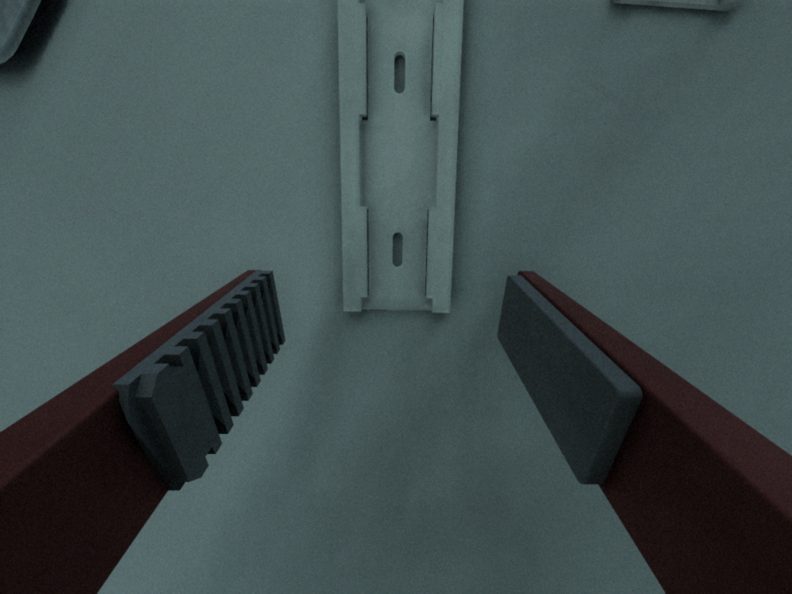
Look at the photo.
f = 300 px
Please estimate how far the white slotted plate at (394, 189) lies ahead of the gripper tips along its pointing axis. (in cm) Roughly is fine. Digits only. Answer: 5
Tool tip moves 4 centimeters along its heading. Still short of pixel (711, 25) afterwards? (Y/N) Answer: Y.
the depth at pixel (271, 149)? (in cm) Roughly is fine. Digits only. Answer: 11
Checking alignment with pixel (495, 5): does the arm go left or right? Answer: right
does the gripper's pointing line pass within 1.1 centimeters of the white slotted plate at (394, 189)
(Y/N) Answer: N.
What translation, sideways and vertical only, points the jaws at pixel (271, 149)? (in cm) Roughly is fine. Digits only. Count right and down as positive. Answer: [-5, -4]
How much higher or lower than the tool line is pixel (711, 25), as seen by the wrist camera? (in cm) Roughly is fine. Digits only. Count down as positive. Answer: -8
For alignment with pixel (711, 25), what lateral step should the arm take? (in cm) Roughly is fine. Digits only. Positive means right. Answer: 11
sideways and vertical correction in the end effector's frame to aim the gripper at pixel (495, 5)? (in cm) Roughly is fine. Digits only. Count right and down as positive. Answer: [3, -8]
